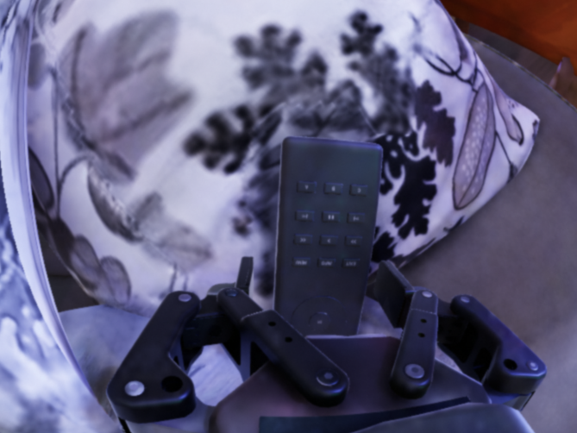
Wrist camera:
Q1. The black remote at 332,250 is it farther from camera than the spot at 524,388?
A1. Yes.

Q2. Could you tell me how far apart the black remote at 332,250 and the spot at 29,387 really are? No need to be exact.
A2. 15 centimeters.

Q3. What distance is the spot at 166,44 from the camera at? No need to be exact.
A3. 12 centimeters.

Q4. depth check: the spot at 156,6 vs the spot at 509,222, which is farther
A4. The spot at 509,222.

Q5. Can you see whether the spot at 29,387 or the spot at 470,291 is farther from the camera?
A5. The spot at 470,291.

